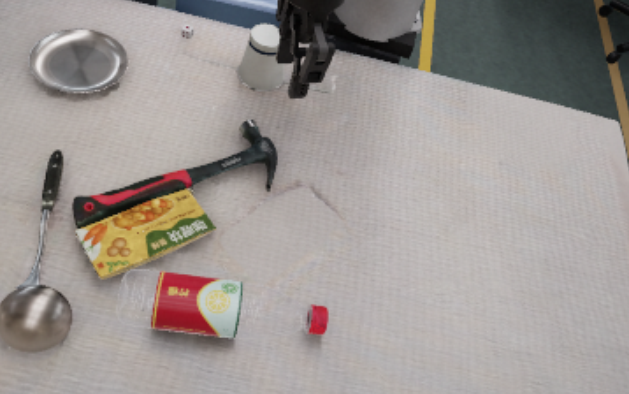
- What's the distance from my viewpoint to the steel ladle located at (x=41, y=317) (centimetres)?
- Around 59cm
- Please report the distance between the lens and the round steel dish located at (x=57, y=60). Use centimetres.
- Around 85cm
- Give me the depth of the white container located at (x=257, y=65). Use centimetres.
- Around 87cm
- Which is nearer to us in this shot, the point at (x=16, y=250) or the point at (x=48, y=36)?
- The point at (x=16, y=250)
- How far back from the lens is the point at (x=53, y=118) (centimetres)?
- Around 79cm
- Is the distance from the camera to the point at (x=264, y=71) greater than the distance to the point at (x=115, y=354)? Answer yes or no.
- Yes
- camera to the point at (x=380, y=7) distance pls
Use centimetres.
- Around 97cm
